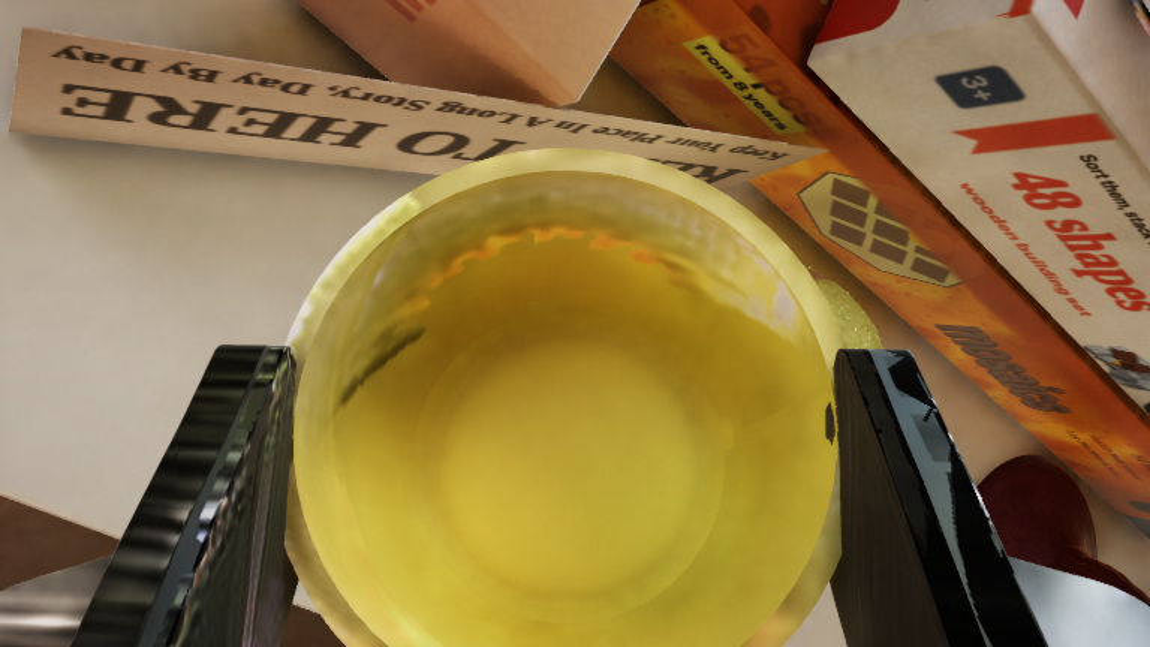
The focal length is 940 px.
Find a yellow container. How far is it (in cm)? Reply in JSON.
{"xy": [547, 424], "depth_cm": 12.7}
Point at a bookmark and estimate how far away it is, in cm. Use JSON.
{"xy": [268, 111], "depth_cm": 16.5}
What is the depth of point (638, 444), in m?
0.126
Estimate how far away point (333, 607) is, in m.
0.089
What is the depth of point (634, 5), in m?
0.174
